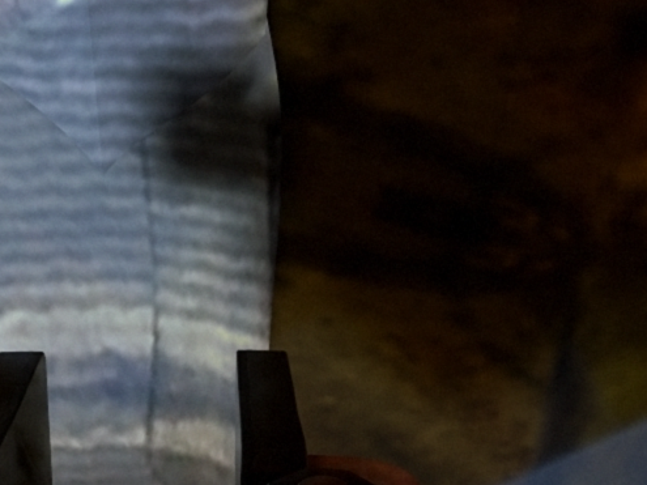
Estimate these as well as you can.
What's the range from the camera to the point at [201, 258]?
approx. 26.8 cm
Next, the distance between the point at [230, 26] and the point at [235, 233].
approx. 5.3 cm
Report the point-to-point distance between the point at [237, 114] and the point at [213, 466].
approx. 10.2 cm
Can you tell if the point at [213, 466] is closer to the camera than the point at [237, 114]? Write 1 for yes and 0 for no.
0
Depth reading at the point at [235, 233]?
approx. 26.8 cm
What's the camera's distance to the point at [230, 26]?
approx. 24.3 cm
Estimate how far the point at [248, 22] lies from the point at [201, 258] in the physical scene.
approx. 6.1 cm
Estimate the distance between the camera and the point at [248, 22].
approx. 24.4 cm
